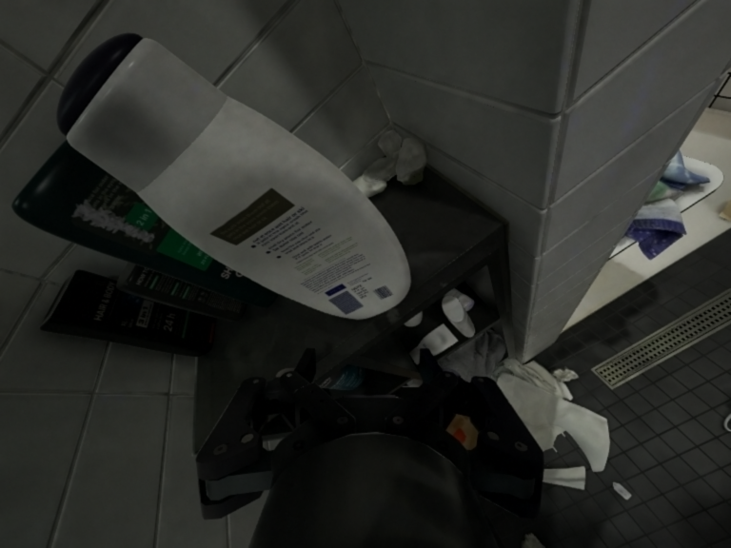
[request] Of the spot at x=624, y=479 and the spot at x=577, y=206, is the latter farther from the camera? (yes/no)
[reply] No
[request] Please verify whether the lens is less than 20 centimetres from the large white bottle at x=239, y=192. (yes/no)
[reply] Yes
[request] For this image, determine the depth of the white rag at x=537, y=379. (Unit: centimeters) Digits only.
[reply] 83.5
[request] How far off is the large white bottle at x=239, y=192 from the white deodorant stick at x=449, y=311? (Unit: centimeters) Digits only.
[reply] 34.5
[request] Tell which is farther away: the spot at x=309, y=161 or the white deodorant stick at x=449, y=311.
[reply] white deodorant stick at x=449, y=311
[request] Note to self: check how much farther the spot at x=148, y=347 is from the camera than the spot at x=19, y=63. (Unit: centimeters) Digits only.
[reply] 13.4
